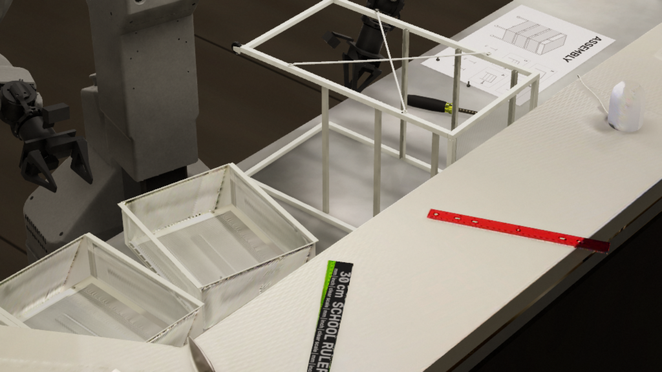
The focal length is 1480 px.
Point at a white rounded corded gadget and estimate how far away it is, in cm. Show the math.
Pixel: (626, 99)
Endpoints: (624, 131), (630, 80)
Size in the image = √((630 − 624)² + (131 − 80)²) = 51 px
Physical size ≈ 9.4 cm
Distance = focal length × physical size / size in the image = 1480 × 9.4 / 51 = 272.8 cm
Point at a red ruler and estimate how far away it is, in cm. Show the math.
Pixel: (545, 236)
Endpoints: (427, 213), (608, 248)
Size in the image = √((608 − 427)² + (248 − 213)²) = 184 px
Physical size ≈ 30.5 cm
Distance = focal length × physical size / size in the image = 1480 × 30.5 / 184 = 245.3 cm
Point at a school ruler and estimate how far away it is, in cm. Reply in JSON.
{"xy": [337, 294], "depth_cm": 231.2}
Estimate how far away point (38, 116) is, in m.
2.689
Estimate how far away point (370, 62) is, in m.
3.300
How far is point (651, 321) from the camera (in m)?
3.290
